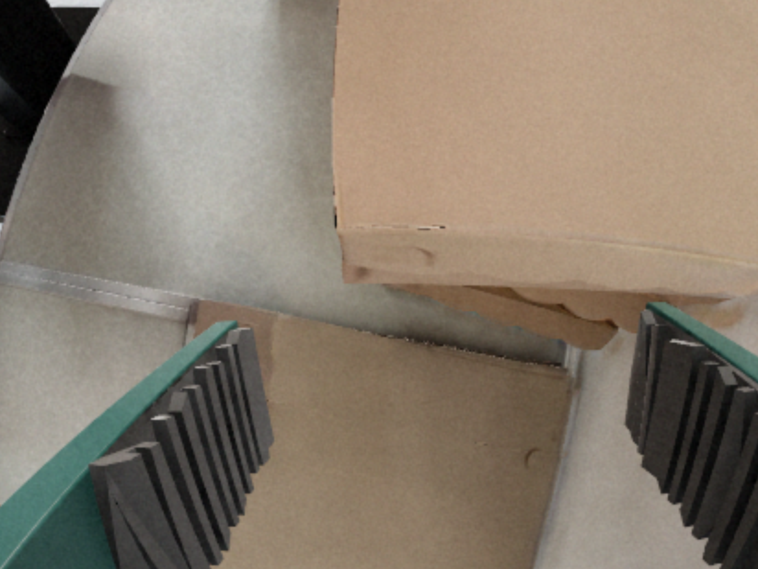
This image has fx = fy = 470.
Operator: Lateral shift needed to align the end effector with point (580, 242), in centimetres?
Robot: 4 cm to the right
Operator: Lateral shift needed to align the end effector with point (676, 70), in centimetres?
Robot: 9 cm to the right
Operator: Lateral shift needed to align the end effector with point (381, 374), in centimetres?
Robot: 4 cm to the left
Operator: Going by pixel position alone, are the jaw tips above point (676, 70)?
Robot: no
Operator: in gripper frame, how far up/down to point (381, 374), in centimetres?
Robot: 13 cm down
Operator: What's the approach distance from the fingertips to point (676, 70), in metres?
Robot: 0.09 m
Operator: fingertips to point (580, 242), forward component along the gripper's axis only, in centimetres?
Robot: 5 cm
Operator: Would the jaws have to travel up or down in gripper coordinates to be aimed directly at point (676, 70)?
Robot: up
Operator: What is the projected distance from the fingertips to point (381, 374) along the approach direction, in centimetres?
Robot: 28 cm
